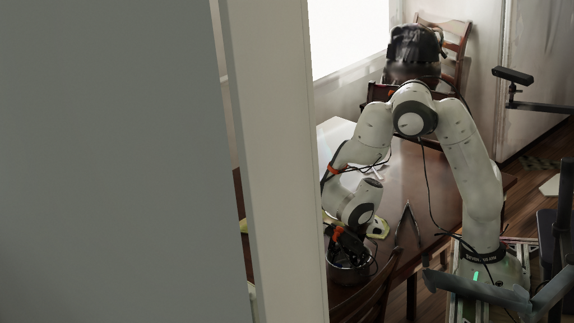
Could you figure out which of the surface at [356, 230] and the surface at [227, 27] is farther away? The surface at [356, 230].
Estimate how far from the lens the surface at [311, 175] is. 1.29 metres.
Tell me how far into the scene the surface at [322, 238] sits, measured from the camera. 1.37 metres.
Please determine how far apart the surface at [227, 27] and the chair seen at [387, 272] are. 1.25 metres.
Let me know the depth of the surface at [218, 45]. 3.55 metres.
